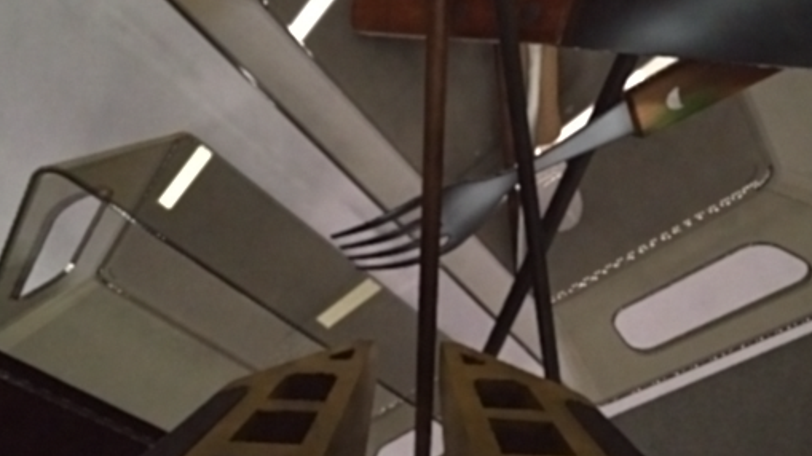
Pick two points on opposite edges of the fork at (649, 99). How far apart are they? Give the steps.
Actual span ≈ 1.5 cm
Endpoints: (641, 81), (664, 129)
Span in pixels = √((664 - 641)² + (129 - 81)²) = 53 px
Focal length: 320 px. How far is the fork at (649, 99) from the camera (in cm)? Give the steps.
Distance from the camera = focal length · actual span / span in pixels = 320 · 1.5 / 53 = 9.1 cm
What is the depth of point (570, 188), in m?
0.10
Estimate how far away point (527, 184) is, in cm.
9.2
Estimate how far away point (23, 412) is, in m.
0.81
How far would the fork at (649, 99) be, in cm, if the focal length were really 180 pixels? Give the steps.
Distance from the camera = focal length · actual span / span in pixels = 180 · 1.5 / 53 = 5.1 cm
